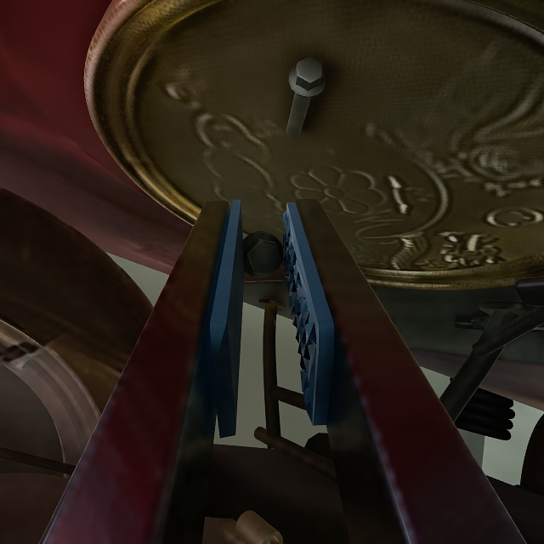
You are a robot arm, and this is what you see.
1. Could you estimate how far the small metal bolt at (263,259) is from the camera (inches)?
3.6 inches
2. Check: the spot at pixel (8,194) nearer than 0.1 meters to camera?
nope
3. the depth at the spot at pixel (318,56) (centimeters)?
12.2 centimeters
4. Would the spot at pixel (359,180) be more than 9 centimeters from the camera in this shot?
yep
